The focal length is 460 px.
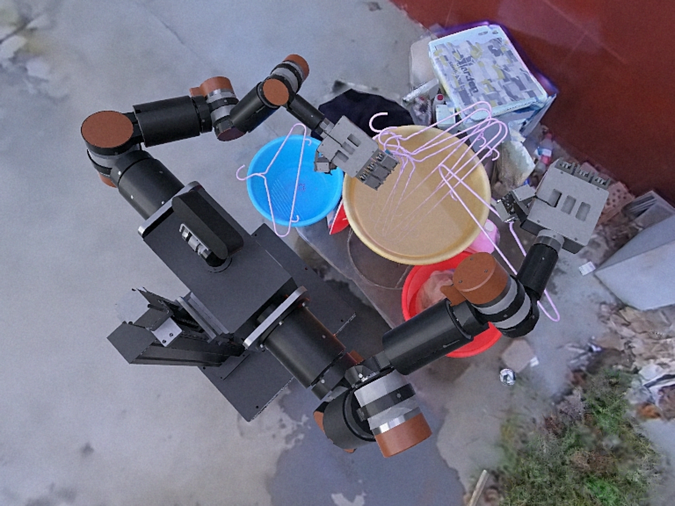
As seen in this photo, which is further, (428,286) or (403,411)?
(428,286)

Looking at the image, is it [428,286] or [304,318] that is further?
[428,286]

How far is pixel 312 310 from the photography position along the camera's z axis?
1753 mm

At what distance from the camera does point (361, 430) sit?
2.558 ft

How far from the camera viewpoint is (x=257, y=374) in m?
1.70

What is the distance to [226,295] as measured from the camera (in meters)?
1.01

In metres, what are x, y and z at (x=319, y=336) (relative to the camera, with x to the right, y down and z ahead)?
(-0.041, 0.189, 1.040)

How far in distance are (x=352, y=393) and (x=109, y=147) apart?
83.4cm

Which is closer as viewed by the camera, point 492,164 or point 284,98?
point 284,98

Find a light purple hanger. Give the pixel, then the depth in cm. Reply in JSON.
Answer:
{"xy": [506, 131], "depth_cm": 118.5}

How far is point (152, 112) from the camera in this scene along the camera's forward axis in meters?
1.14

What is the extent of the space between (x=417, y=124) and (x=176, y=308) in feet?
5.16

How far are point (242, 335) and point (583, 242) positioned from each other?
2.387ft

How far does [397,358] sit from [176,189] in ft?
2.38

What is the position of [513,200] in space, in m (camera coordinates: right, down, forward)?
(0.289, -0.086, 0.751)

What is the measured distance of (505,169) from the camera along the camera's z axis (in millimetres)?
1976

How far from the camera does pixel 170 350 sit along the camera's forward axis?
112.7cm

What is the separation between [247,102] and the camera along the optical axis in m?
1.14
